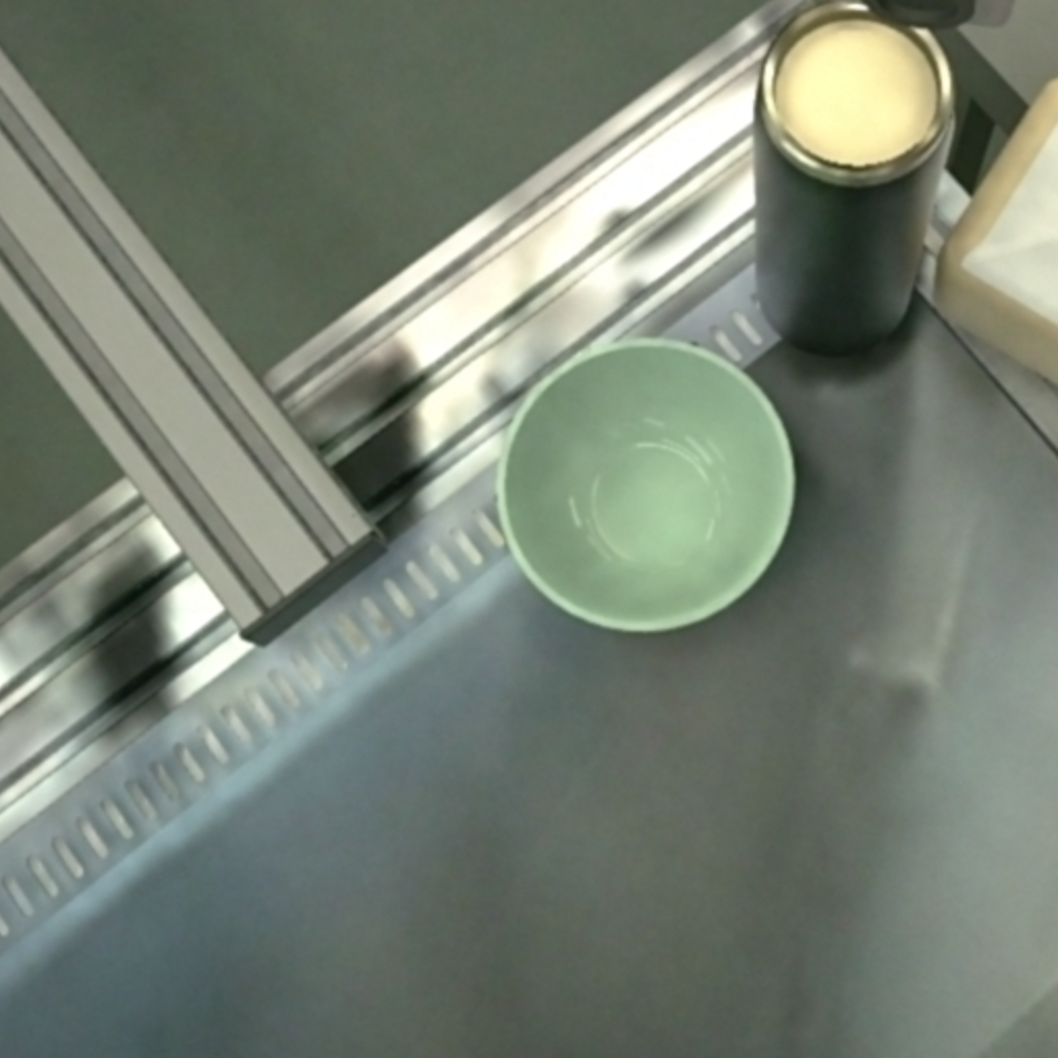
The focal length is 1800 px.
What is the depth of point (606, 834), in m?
0.68
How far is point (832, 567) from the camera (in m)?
0.71
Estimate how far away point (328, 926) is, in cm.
67.1
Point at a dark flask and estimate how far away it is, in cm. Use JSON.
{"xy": [834, 127], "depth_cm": 55.2}
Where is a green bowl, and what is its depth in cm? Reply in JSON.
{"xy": [586, 478], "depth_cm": 71.1}
